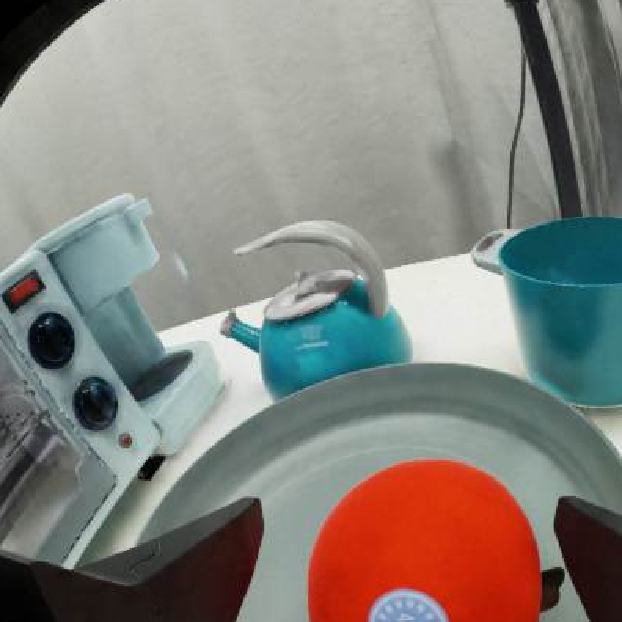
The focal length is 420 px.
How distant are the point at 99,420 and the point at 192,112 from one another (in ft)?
2.99

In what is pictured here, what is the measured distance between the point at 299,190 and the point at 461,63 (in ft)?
1.51

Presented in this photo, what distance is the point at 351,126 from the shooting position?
0.88m

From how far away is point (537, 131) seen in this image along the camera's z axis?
740mm

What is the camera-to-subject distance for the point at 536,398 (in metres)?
0.18

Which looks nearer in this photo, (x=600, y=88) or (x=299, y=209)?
(x=600, y=88)

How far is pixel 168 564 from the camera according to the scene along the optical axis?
0.06 meters

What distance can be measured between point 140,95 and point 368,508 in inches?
46.30

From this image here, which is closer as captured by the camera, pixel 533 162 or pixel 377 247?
pixel 533 162

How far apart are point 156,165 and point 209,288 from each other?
38.0 cm

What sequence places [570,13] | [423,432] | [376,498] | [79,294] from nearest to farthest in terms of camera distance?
[376,498], [423,432], [79,294], [570,13]

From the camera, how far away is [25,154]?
3.655 ft

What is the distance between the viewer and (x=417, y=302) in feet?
1.32

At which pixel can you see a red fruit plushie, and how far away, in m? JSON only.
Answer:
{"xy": [448, 592], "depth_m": 0.077}

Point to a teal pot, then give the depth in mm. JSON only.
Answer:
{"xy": [621, 278], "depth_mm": 237}

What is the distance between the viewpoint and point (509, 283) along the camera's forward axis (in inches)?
8.21

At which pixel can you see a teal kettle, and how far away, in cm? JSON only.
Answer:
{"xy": [338, 340], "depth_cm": 27.1}

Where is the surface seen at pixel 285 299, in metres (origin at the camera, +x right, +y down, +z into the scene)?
(-0.018, -0.009, 0.302)

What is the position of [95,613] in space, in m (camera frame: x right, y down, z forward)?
(-0.033, 0.038, 0.043)

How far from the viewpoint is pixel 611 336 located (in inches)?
6.52
